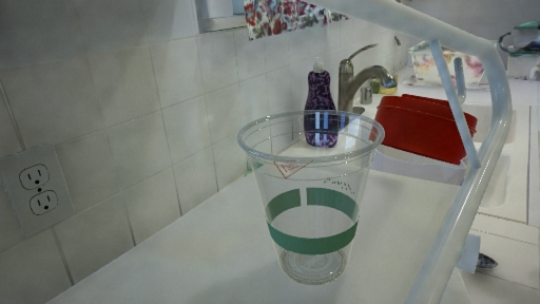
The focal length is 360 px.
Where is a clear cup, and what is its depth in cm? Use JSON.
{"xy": [305, 196], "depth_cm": 20.7}
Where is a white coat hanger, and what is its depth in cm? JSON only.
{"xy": [436, 278], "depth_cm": 9.7}
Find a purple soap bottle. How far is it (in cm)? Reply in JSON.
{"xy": [323, 96], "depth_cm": 95.6}
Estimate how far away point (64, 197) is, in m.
0.512
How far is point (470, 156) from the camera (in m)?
0.130
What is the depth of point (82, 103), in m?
0.515
